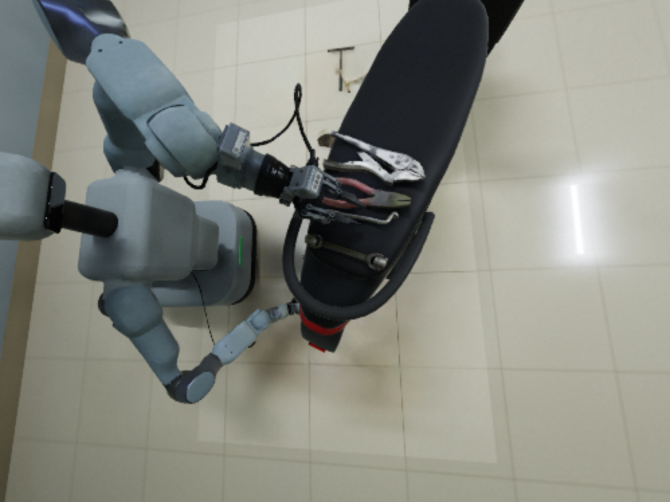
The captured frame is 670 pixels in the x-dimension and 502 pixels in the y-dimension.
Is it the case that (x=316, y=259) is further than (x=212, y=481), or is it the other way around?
(x=212, y=481)

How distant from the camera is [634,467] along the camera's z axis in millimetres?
1003

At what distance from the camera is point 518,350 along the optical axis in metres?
1.120

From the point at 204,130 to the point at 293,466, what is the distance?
1600mm

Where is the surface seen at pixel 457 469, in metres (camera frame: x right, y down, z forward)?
(0.604, 1.078, 1.091)

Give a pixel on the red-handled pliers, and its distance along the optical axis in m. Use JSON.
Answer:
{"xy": [391, 200], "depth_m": 0.430}

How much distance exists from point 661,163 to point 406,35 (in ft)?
5.277

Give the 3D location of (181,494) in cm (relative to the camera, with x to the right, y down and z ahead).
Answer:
(-87.3, 138.5, 124.8)

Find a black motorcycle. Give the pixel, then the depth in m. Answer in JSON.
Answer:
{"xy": [427, 116], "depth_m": 0.496}

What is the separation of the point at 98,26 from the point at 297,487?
6.012 feet

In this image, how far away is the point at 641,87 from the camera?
120.1 cm

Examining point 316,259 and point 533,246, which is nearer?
point 316,259

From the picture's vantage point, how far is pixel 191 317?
4.510ft

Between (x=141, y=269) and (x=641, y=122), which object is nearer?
(x=141, y=269)

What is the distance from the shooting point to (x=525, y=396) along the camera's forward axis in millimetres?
1092

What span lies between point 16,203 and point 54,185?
67 mm

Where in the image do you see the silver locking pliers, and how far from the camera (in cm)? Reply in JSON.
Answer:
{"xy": [412, 173], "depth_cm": 43.4}

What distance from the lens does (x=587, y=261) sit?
1.131 meters

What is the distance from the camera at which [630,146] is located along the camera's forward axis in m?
1.171

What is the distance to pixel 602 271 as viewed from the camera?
1116 millimetres
